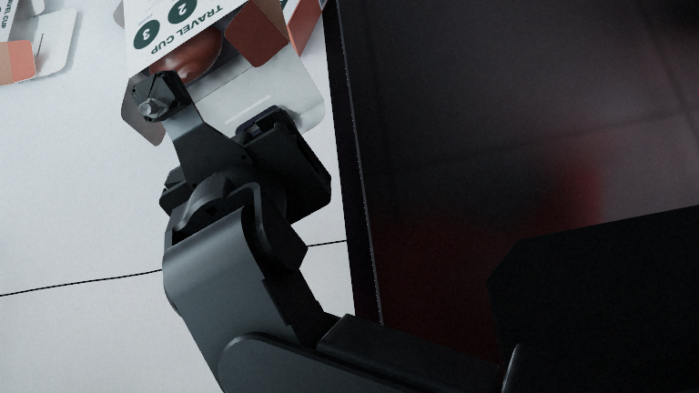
**Question:** Find the depth of pixel 692,285.
**Answer:** It's about 1328 mm away.

**Question:** Find the depth of pixel 19,124.
**Answer:** It's about 1096 mm away.

**Question:** Find the depth of pixel 113,244.
**Answer:** It's about 962 mm away.

**Question:** Find the depth of pixel 194,323.
**Answer:** It's about 526 mm away.

**Question:** Find the depth of pixel 683,333.
**Answer:** It's about 1289 mm away.

